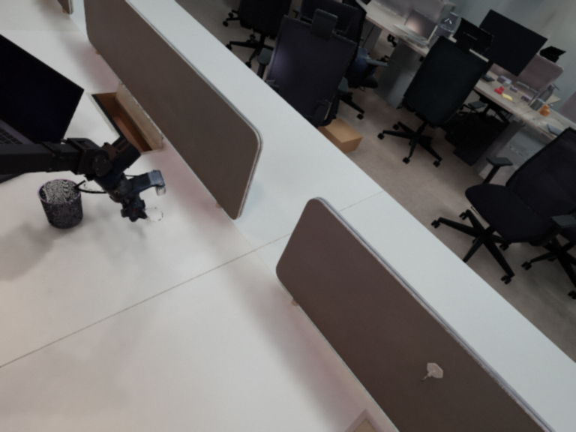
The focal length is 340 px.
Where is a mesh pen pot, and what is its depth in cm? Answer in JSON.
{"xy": [61, 220], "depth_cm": 85.2}
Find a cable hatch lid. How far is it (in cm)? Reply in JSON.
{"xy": [133, 112], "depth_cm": 127.2}
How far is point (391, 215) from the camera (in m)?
1.344
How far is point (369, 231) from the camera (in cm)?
123.8
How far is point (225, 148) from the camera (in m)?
0.948
